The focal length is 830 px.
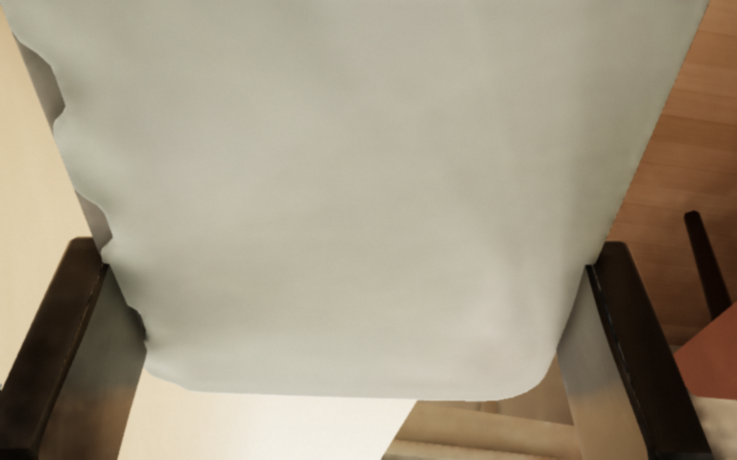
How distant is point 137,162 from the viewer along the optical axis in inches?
3.50

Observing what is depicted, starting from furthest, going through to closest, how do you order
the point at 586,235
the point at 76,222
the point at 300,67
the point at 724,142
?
the point at 724,142
the point at 76,222
the point at 586,235
the point at 300,67

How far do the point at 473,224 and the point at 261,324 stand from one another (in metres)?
0.036

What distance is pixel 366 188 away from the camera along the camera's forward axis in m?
0.092

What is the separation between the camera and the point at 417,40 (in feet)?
0.249

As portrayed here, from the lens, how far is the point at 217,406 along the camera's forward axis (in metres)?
0.229

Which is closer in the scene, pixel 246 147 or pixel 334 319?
pixel 246 147

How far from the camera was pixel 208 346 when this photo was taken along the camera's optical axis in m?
0.121

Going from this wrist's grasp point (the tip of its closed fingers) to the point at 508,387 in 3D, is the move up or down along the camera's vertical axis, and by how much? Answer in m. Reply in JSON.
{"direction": "down", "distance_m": 0.021}

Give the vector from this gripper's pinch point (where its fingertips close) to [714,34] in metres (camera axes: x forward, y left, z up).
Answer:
(0.955, -0.452, 0.258)

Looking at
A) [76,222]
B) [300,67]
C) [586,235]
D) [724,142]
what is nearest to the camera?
[300,67]

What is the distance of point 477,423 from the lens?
111.3 centimetres

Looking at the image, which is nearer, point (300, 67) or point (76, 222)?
point (300, 67)

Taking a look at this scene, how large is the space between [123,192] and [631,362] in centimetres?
6.0

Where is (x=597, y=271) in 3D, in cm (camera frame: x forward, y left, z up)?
(10.3, -2.9, -0.5)

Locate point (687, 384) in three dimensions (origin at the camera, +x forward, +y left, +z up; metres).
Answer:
(1.188, -0.458, -0.222)

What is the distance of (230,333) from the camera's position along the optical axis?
4.63 inches

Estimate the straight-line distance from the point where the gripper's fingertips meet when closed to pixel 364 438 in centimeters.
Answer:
13.9

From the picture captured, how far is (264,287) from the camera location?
10.8cm

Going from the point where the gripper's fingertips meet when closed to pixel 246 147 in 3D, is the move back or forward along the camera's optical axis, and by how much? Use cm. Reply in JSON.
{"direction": "back", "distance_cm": 3.4}

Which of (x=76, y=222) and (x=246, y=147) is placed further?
(x=76, y=222)

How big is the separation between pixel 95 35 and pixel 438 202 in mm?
41

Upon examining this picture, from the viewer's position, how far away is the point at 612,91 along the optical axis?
0.265 ft

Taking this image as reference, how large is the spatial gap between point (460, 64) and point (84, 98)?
0.037 meters

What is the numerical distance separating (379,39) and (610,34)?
0.021 metres

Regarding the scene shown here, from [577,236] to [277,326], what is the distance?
4.3cm

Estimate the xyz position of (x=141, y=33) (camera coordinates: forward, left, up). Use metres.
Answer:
(0.075, 0.021, 0.018)
